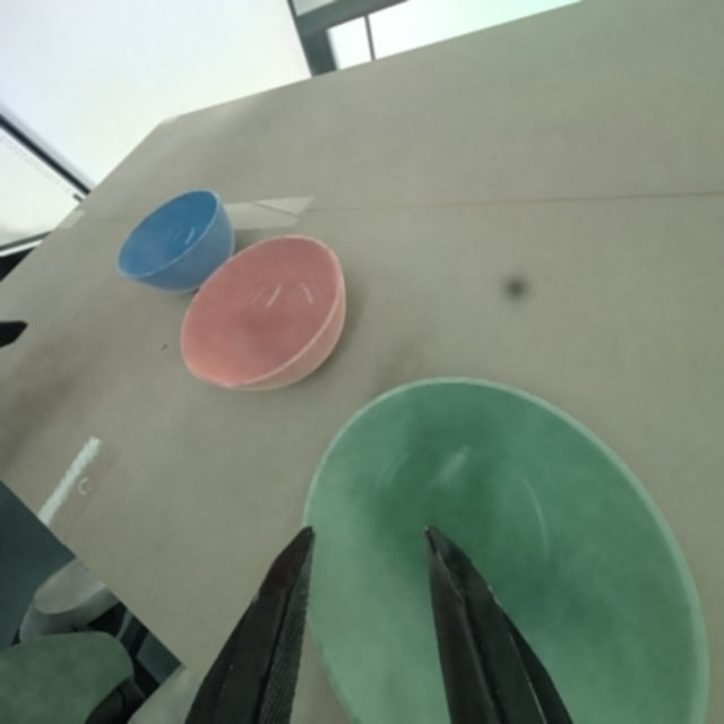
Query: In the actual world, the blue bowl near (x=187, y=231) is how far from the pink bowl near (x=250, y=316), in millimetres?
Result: Approximately 199 mm.
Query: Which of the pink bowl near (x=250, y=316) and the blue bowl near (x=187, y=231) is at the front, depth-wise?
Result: The pink bowl.
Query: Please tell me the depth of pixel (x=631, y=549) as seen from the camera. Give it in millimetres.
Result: Approximately 94 mm.
